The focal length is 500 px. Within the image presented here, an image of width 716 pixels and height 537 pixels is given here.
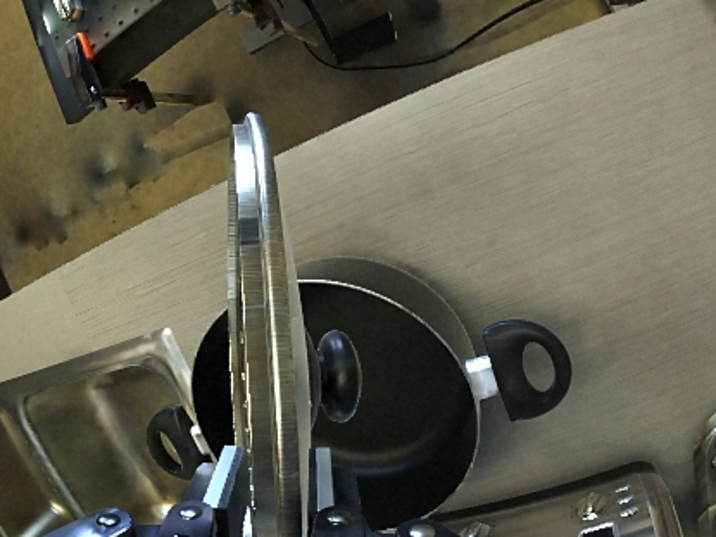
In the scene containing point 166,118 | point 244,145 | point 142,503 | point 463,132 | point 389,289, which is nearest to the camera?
point 244,145

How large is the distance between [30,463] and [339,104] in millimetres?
1250

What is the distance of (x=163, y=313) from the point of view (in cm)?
52.8

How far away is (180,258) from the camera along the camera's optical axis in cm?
50.3

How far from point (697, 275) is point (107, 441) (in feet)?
3.021

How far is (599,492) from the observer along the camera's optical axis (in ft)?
1.378

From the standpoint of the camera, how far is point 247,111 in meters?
1.415

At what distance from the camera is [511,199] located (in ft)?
1.353

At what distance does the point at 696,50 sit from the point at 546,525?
1.467 feet

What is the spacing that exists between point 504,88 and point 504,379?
0.232 m

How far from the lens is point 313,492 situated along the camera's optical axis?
122 mm

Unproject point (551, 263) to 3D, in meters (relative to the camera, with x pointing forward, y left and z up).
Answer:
(0.419, -0.170, 0.003)

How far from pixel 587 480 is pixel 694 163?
32.3 centimetres

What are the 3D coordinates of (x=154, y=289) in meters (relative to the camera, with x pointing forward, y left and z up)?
(0.522, 0.224, -0.025)

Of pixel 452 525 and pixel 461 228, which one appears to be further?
pixel 452 525

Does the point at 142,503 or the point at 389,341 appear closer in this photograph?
the point at 389,341

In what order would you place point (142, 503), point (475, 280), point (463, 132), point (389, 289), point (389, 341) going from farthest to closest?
point (142, 503), point (389, 341), point (475, 280), point (463, 132), point (389, 289)

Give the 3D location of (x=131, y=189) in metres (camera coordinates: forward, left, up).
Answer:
(1.581, 0.774, 0.268)

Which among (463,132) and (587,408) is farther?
(587,408)

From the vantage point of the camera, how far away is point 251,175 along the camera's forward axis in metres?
0.148

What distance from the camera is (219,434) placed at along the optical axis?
44.6cm

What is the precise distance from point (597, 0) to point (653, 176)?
104.6 centimetres

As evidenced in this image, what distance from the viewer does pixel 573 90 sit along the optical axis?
0.375m
